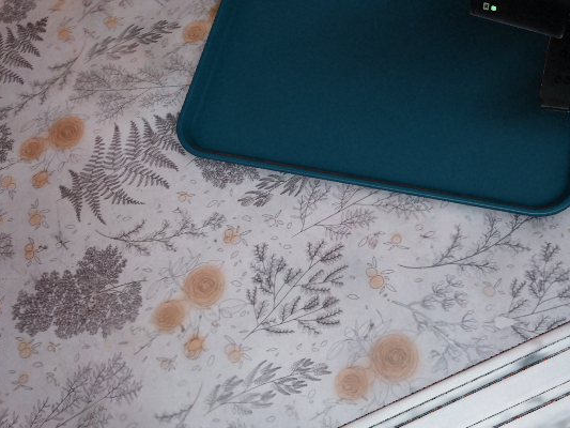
Pixel 504,348 lies at roughly 52.2 cm from the camera.
The depth at pixel 491,139 is 58.6 cm.
Looking through the camera, pixel 132,203 is about 64.1 cm away.
The z-distance from the camera to pixel 564,291 is 52.9 cm.
The distance of pixel 132,203 from pixel 491,139 is about 34.8 cm.
